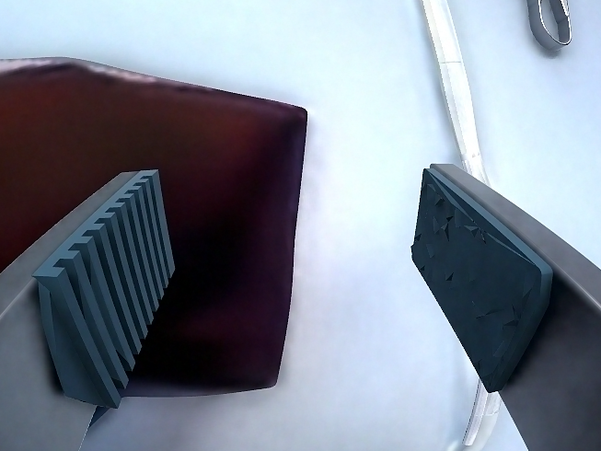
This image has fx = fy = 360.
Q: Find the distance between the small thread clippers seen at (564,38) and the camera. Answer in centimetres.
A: 11.9 centimetres
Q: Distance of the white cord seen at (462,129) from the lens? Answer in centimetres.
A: 11.7 centimetres
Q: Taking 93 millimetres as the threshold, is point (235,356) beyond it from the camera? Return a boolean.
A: true
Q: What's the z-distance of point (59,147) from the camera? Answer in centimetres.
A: 10.3 centimetres
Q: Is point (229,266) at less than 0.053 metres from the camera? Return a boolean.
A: false
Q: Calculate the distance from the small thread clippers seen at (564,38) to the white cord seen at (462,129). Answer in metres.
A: 0.084 metres
